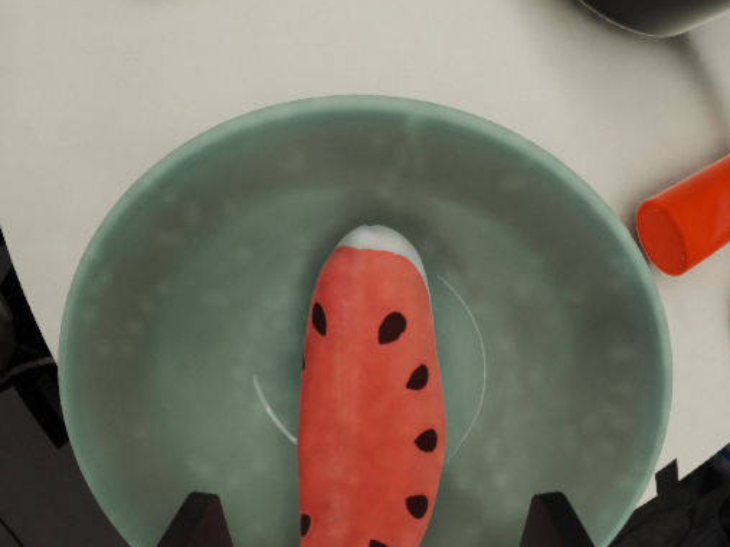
What's the camera depth reading for the orange red squeeze bottle seen at (x=727, y=197), in inches? Answer: 4.8 in
Compute the norm of the vector from the watermelon slice toy seen at (x=354, y=514) to the orange red squeeze bottle seen at (x=727, y=197). Use inches. Answer: 7.6 in
Please report how much more distance separates the camera from the surface at (x=16, y=281) than from the surface at (x=334, y=215). Use inches. Answer: 25.5 in
The watermelon slice toy seen at (x=354, y=514): less than 8.5 in from camera? Yes or no? Answer: Yes
Which one's further back, the surface at (x=376, y=377) or the surface at (x=464, y=150)? Answer: The surface at (x=376, y=377)
How far is it from the surface at (x=334, y=215) over to the surface at (x=16, y=281), in inches? Answer: 43.5 in
